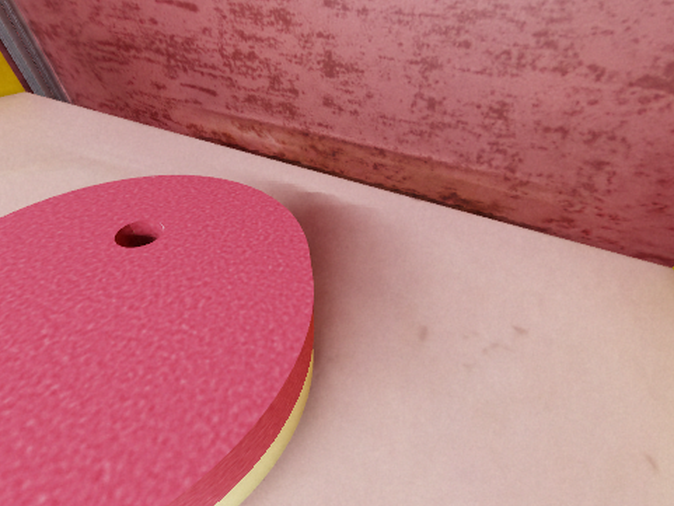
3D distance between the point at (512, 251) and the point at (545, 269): 0.016 m.
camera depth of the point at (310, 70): 0.321 m.
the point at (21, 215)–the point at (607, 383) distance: 0.195 m.
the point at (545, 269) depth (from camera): 0.136 m.
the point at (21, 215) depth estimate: 0.089 m.
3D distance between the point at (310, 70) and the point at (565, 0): 0.223 m.
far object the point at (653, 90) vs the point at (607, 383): The point at (653, 90).
